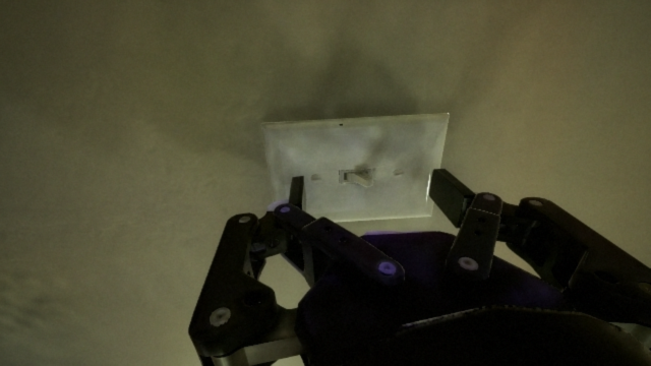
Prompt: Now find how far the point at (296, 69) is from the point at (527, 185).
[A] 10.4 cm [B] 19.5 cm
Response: [B] 19.5 cm

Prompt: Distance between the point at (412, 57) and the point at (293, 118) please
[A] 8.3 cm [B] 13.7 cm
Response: [A] 8.3 cm

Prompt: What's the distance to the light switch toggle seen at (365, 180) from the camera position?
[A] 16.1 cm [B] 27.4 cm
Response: [A] 16.1 cm

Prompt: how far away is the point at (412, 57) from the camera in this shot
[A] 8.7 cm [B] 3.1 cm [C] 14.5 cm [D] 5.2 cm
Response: [C] 14.5 cm

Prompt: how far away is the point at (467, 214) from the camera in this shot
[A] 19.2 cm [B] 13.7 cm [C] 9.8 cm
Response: [C] 9.8 cm

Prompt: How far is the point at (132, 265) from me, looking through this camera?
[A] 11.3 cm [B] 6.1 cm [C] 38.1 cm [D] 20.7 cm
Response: [D] 20.7 cm

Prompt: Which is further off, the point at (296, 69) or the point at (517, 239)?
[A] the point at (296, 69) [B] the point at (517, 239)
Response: [A] the point at (296, 69)

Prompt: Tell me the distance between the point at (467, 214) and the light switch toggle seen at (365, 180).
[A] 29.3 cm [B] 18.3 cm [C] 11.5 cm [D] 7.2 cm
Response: [D] 7.2 cm

